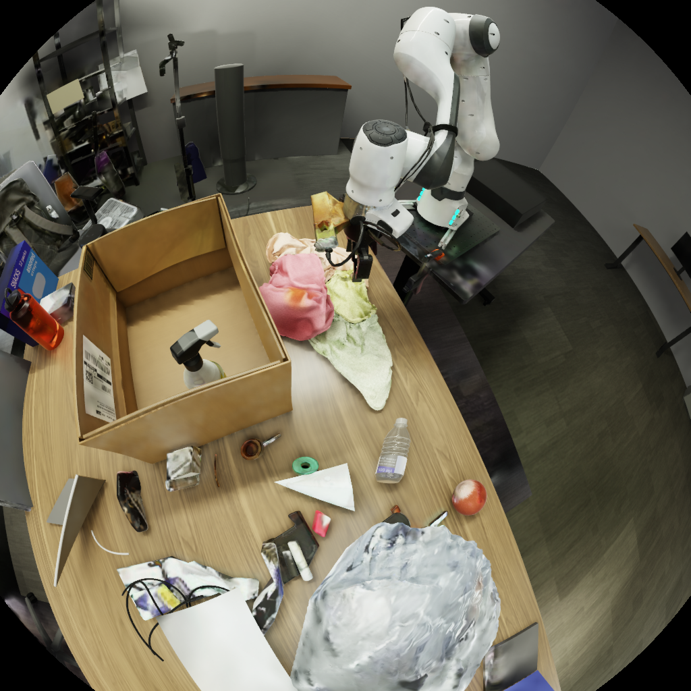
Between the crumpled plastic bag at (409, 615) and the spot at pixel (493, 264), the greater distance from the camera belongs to the spot at pixel (493, 264).
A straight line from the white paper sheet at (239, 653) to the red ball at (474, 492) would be 57.3 cm long.
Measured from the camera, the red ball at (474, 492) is 52.5 cm away.
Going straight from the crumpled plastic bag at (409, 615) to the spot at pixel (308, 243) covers 91.5 cm.
